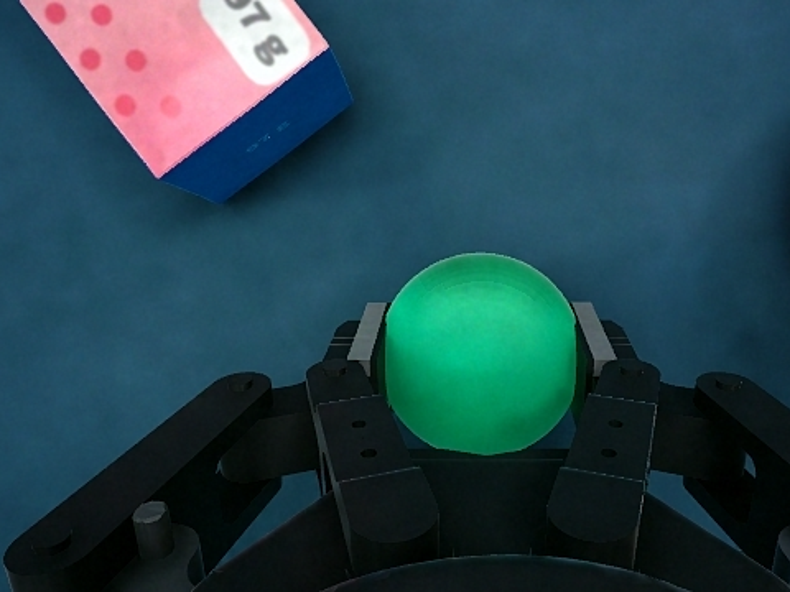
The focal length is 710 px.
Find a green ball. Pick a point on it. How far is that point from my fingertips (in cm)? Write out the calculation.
Where the fingertips would meet: at (479, 342), depth ≈ 18.9 cm
Green ball: at (450, 344), depth ≈ 15.8 cm
Forward = object depth - fingertip depth = 15.8 - 18.9 = -3.1 cm
Right of the fingertips ≈ -0.7 cm
Down from the fingertips ≈ -0.2 cm
Straight-line distance = √(forward² + right² + down²) = √((-3.1)² + (-0.7)² + (-0.2)²) = 3.2 cm
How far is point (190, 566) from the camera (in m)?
0.107
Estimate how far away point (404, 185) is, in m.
0.218
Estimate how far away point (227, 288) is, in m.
0.219
